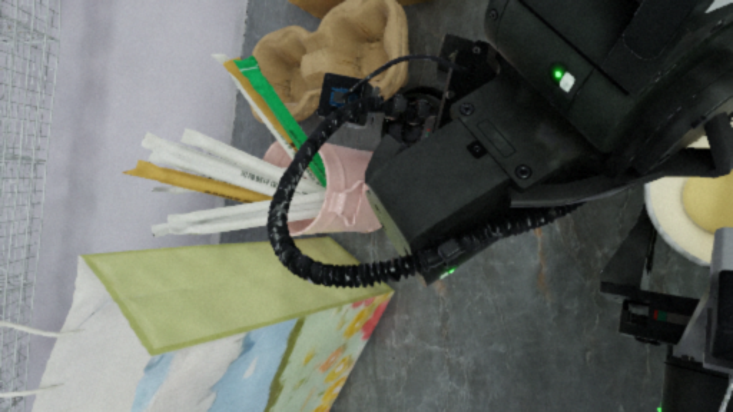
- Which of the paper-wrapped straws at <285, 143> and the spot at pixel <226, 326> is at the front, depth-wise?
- The spot at pixel <226, 326>.
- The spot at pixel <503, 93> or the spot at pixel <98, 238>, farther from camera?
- The spot at pixel <98, 238>.
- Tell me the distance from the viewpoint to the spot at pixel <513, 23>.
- 6.1 inches.
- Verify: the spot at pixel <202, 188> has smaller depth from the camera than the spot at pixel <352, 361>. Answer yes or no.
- Yes.
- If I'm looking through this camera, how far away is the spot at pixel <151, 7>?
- 22.0 inches.
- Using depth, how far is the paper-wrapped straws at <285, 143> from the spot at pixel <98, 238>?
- 12.9 inches.
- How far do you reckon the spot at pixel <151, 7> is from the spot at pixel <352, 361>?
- 20.2 inches.
